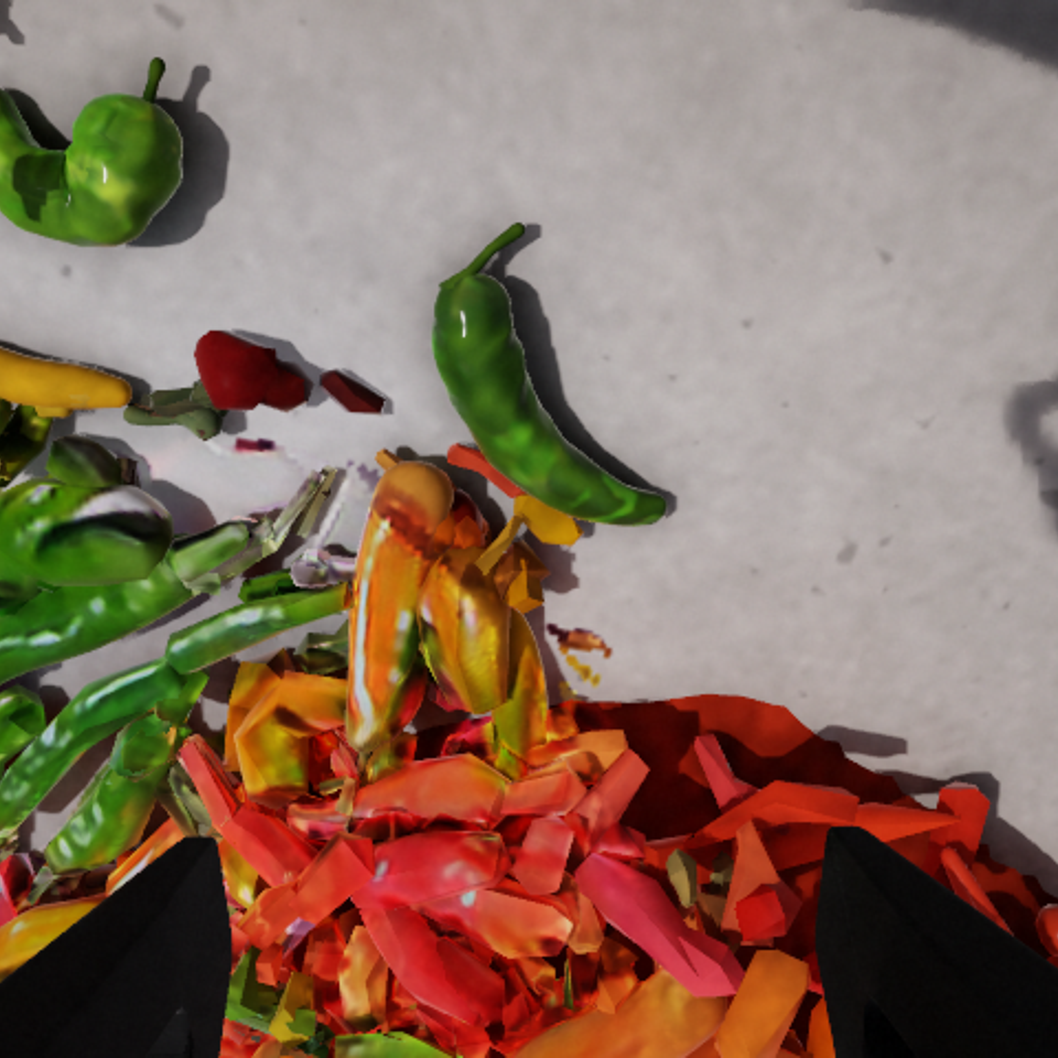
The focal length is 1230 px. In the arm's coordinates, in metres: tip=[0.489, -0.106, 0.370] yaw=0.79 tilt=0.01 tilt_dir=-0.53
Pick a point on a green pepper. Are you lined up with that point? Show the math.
Green pepper: pixel (34, 644)
Where the gripper would land: (503, 194)
Offset right in the image ≈ -0.164 m
Offset up in the image ≈ -0.141 m
Image right, in the arm's axes = (cos(yaw), sin(yaw)) = (cos(0.79), sin(0.79)) = (0.704, 0.710)
Image up, in the arm's axes = (-sin(yaw), cos(yaw)) = (-0.710, 0.704)
Move = offset right × image right + offset up × image up = -0.164 × (0.704, 0.710) + (-0.141) × (-0.710, 0.704) = (-0.015, -0.216) m
New position = tip + move = (0.489, -0.106) + (-0.015, -0.216) = (0.474, -0.322) m
Distance to move = √((-0.015)² + (-0.216)²) = 0.217 m
Lined up (within 0.02 m)? 0.217 ≥ 0.02, so no
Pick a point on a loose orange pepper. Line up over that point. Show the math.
Loose orange pepper: pixel (382, 644)
Where the gripper would land: (503, 194)
Offset right in the image ≈ -0.045 m
Offset up in the image ≈ -0.146 m
Image right, in the arm's axes = (cos(yaw), sin(yaw)) = (cos(0.79), sin(0.79)) = (0.704, 0.710)
Image up, in the arm's axes = (-sin(yaw), cos(yaw)) = (-0.710, 0.704)
Move = offset right × image right + offset up × image up = -0.045 × (0.704, 0.710) + (-0.146) × (-0.710, 0.704) = (0.072, -0.135) m
New position = tip + move = (0.489, -0.106) + (0.072, -0.135) = (0.561, -0.241) m
Distance to move = √(0.072² + (-0.135)²) = 0.153 m
Lined up to begin with (within 0.02 m)? 0.153 ≥ 0.02, so no
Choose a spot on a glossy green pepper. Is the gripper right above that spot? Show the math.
Glossy green pepper: pixel (142, 148)
Where the gripper would land: (503, 194)
Offset right in the image ≈ -0.102 m
Offset up in the image ≈ 0.021 m
Image right, in the arm's axes = (cos(yaw), sin(yaw)) = (cos(0.79), sin(0.79)) = (0.704, 0.710)
Image up, in the arm's axes = (-sin(yaw), cos(yaw)) = (-0.710, 0.704)
Move = offset right × image right + offset up × image up = -0.102 × (0.704, 0.710) + 0.021 × (-0.710, 0.704) = (-0.087, -0.058) m
New position = tip + move = (0.489, -0.106) + (-0.087, -0.058) = (0.402, -0.164) m
Distance to move = √((-0.087)² + (-0.058)²) = 0.105 m
Lined up (within 0.02 m)? 0.105 ≥ 0.02, so no
